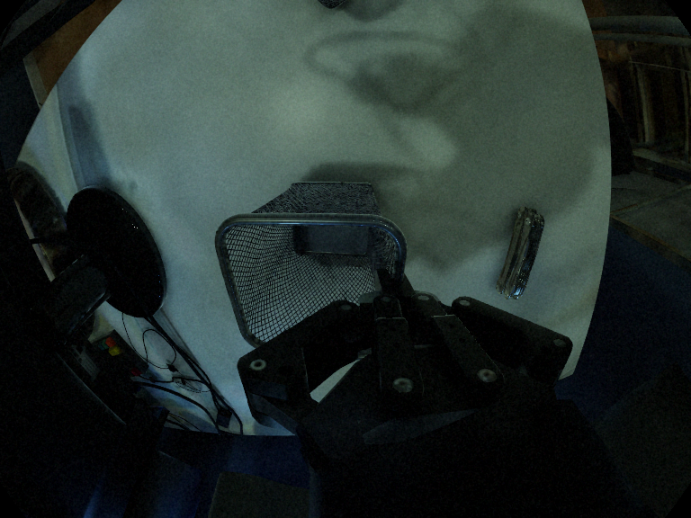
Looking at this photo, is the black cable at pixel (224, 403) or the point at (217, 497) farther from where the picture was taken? the black cable at pixel (224, 403)
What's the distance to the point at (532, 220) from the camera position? ~8.5in
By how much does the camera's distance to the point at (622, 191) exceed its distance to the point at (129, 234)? ~6.6in
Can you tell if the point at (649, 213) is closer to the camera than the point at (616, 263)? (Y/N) Y
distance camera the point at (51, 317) ~6.8in
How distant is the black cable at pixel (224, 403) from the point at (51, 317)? ~14.4in
